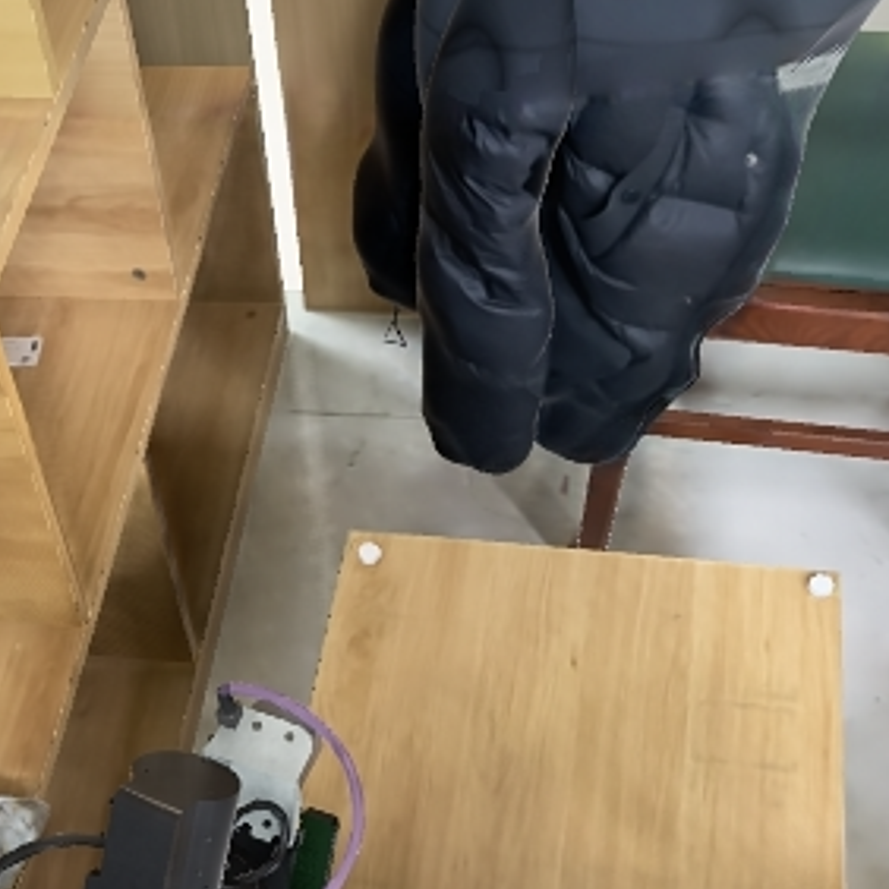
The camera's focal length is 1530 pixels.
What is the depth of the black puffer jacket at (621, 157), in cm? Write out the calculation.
Physical span: about 38.0 cm
Edges: (375, 45), (781, 230)
Span in pixels = sqrt((781 - 375)^2 + (230 - 45)^2) = 446 px
Depth = focal length * physical span / span in pixels = 1530 * 38.0 / 446 = 130.4 cm
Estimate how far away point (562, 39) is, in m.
1.158
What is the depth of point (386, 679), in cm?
116.2
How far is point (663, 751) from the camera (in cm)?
109.9
